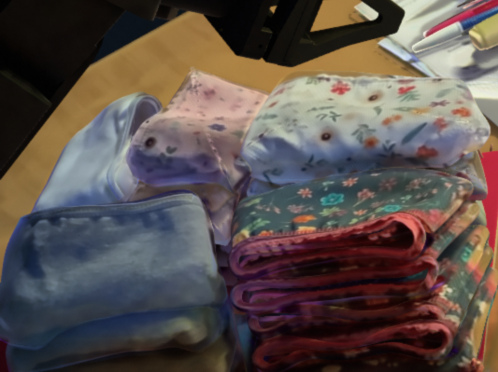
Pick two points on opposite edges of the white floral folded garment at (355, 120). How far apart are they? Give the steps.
Physical size ≈ 13.2 cm
Endpoints: (246, 131), (478, 108)
Size in pixels = √((478 − 246)² + (131 − 108)²) = 233 px
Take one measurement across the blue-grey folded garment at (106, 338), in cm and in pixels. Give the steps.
Physical size ≈ 12.6 cm
Endpoints: (5, 352), (221, 323)
Size in pixels = √((221 − 5)² + (352 − 323)²) = 218 px
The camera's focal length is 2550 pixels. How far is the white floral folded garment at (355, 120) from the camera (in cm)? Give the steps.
Distance from the camera = focal length × physical size / size in pixels = 2550 × 13.2 / 233 = 144.5 cm
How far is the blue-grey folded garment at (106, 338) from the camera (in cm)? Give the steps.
Distance from the camera = focal length × physical size / size in pixels = 2550 × 12.6 / 218 = 147.4 cm
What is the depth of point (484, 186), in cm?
141.5
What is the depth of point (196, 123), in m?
1.453
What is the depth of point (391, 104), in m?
1.440
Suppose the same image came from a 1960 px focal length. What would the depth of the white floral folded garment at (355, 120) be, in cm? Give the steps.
Distance from the camera = focal length × physical size / size in pixels = 1960 × 13.2 / 233 = 111.0 cm
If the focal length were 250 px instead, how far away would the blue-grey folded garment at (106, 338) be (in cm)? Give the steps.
Distance from the camera = focal length × physical size / size in pixels = 250 × 12.6 / 218 = 14.4 cm
